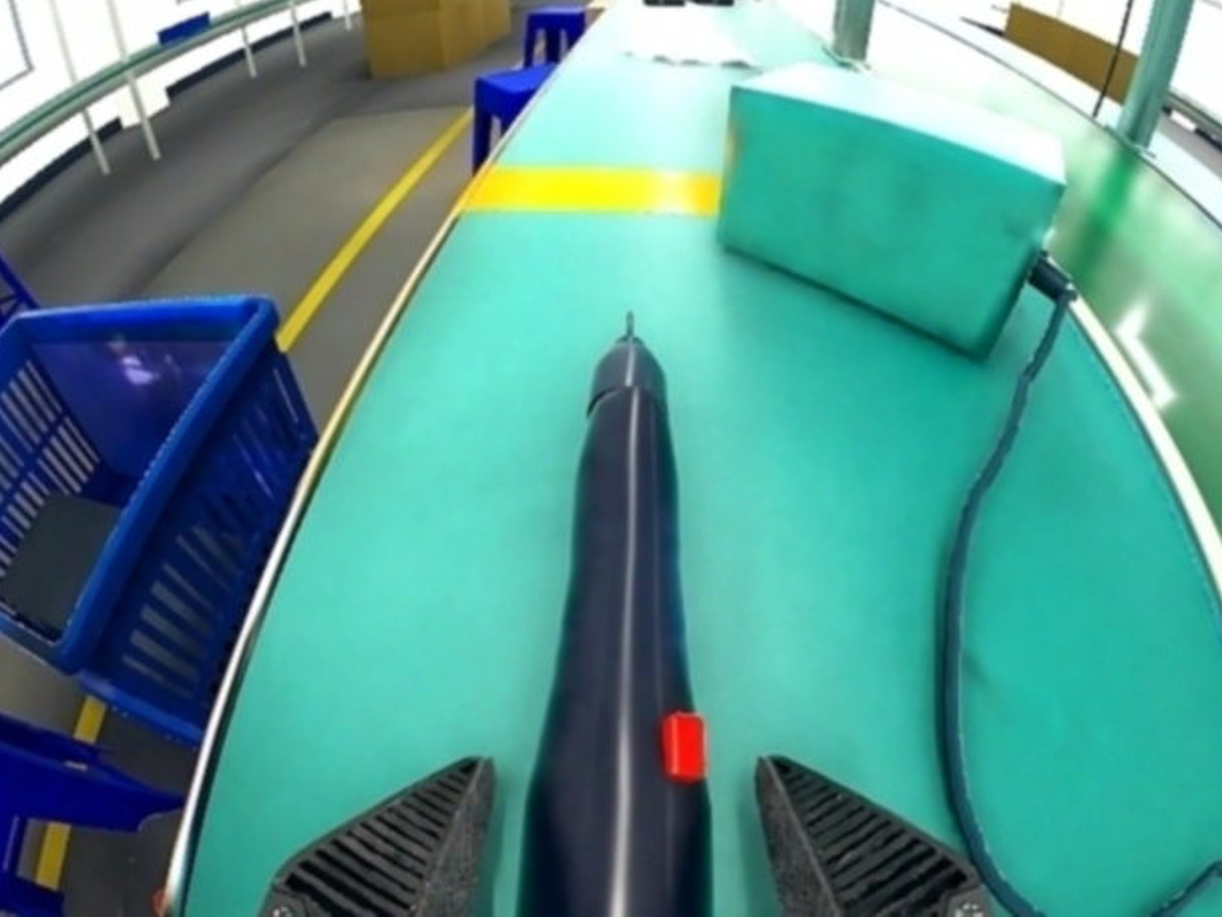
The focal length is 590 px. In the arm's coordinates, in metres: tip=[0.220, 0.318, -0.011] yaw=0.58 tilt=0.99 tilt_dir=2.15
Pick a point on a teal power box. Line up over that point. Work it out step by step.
Teal power box: pixel (857, 218)
Going straight down, the gripper lands at: (624, 772)
Offset right in the picture: about 0.105 m
Offset up in the picture: about 0.204 m
Picture right, in the arm's axes = (cos(yaw), sin(yaw)) = (cos(0.58), sin(0.58)) = (0.836, 0.548)
Picture up, in the arm's axes = (-sin(yaw), cos(yaw)) = (-0.548, 0.836)
Move = offset right * picture right + offset up * picture up = 0.105 * (0.836, 0.548) + 0.204 * (-0.548, 0.836) = (-0.024, 0.228) m
Target = tip + move = (0.220, 0.318) + (-0.024, 0.228) = (0.196, 0.546) m
Length of the move = sqrt((-0.024)^2 + 0.228^2) = 0.229 m
Lined up already (within 0.02 m)? 0.229 >= 0.02, so no
